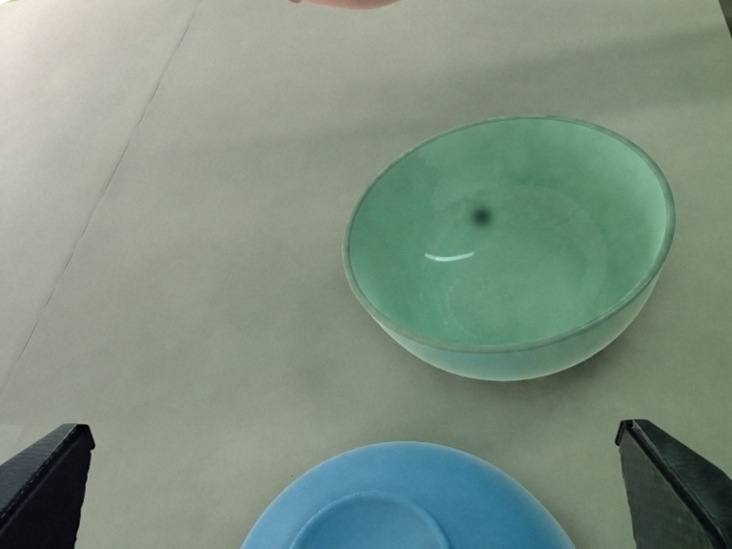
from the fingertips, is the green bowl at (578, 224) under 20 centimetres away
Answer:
No
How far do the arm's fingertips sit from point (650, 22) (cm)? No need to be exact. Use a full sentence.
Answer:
The Euclidean distance from the gripper fingertips to point (650, 22) is 43 centimetres.
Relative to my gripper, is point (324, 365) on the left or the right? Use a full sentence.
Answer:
To line up with point (324, 365), the gripper must shift left.
